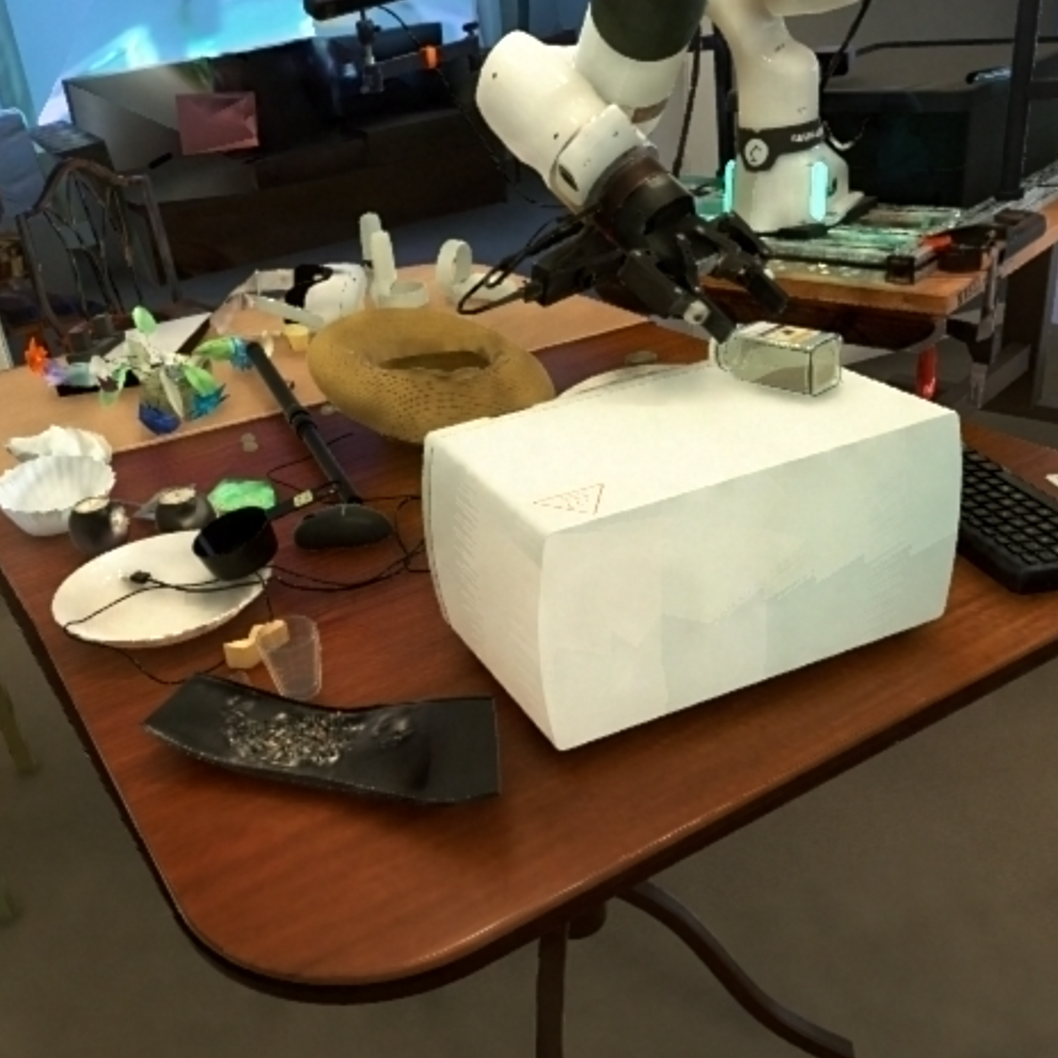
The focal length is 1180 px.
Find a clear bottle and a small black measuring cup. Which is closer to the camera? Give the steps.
Clear bottle: at (785, 361), depth ≈ 93.9 cm
Small black measuring cup: at (242, 527), depth ≈ 122.5 cm
Comparison: 93.9 < 122.5
Answer: clear bottle
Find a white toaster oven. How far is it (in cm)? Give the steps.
Pixel: (755, 548)
Edge pixels: (442, 611), (959, 436)
Size in the image = sqrt((959 - 442)^2 + (611 - 436)^2) = 546 px
Physical size ≈ 42.5 cm
Distance from the camera = focal length * physical size / size in the image = 1180 * 42.5 / 546 = 91.8 cm
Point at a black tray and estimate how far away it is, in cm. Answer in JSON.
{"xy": [322, 749], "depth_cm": 93.5}
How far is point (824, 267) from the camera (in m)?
1.649
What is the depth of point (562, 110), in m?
1.022
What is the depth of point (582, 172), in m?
0.978
